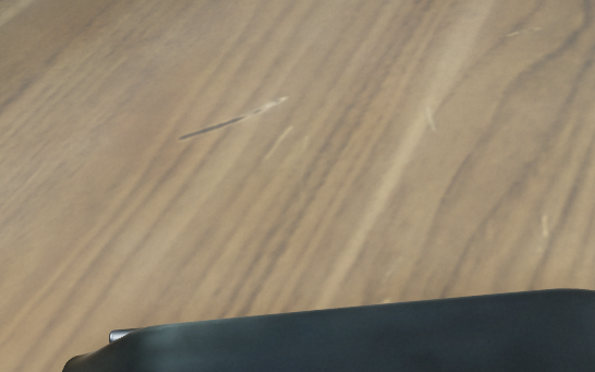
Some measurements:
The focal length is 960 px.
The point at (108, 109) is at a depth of 31.6 cm.
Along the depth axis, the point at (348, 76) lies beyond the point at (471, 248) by 7.4 cm.
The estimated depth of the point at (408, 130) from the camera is 29.1 cm.
